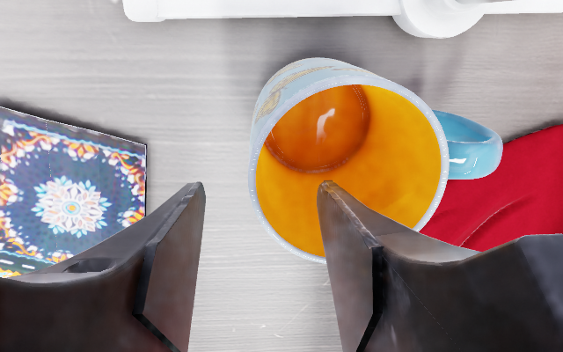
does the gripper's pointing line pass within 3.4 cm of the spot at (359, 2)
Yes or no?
No.
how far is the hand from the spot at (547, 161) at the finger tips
Close to 23.6 cm.
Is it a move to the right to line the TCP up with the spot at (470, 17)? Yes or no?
Yes.
